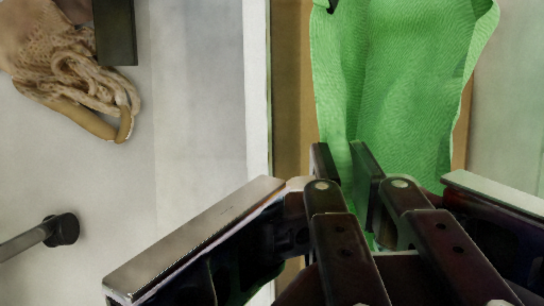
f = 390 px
Query: What depth does the camera see the stool at 68,230 at?
Result: 31.0 inches
Query: What's the depth of the spot at pixel 111,253 in this frame?
Result: 33.3 inches
Query: Looking at this photo, what's the depth of the spot at pixel 29,72?
Result: 29.1 inches
Query: Need depth of the spot at pixel 389,44 from the camera.
Result: 8.9 inches
